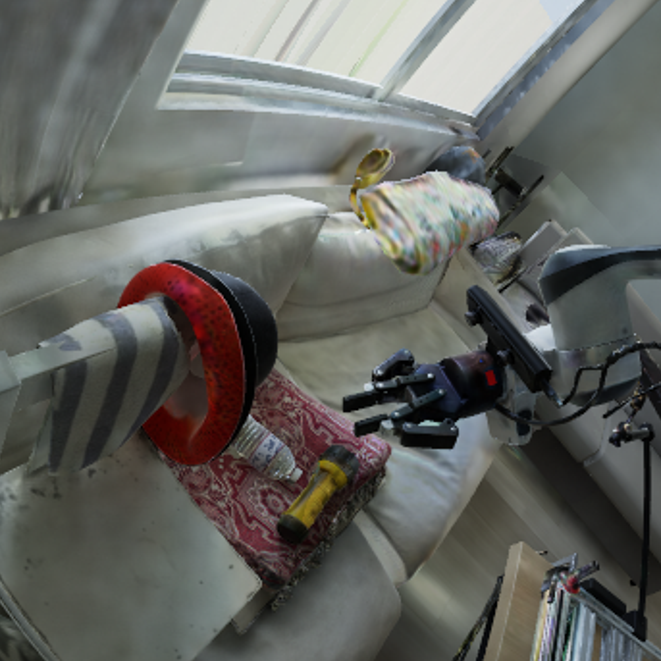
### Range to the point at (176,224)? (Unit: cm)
72.2 cm

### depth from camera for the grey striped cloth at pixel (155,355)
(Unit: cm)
38.7 cm

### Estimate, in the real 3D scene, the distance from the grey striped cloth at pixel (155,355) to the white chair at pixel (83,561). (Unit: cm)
25.6 cm

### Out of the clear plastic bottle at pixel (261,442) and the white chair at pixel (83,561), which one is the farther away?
the clear plastic bottle

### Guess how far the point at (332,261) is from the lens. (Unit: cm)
110.3 cm

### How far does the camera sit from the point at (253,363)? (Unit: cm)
44.9 cm

